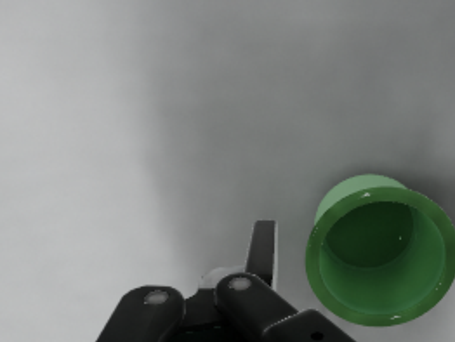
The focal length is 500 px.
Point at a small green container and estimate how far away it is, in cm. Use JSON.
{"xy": [398, 250], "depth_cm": 21.1}
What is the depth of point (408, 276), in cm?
20.1
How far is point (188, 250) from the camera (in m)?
0.219
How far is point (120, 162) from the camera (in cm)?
20.7
